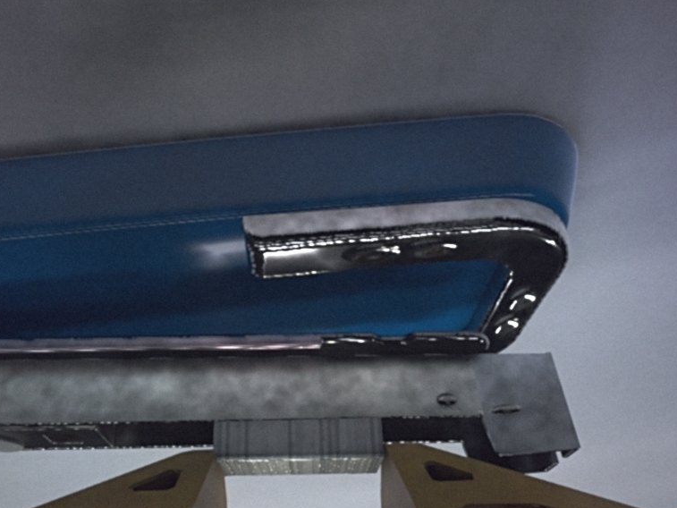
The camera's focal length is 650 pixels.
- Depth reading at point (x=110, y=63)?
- 76 millimeters
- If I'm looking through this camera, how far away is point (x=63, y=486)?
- 238 millimeters
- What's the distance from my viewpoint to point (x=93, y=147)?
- 88 millimeters
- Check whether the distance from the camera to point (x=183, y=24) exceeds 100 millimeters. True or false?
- false
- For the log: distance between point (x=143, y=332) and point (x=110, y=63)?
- 50 millimeters
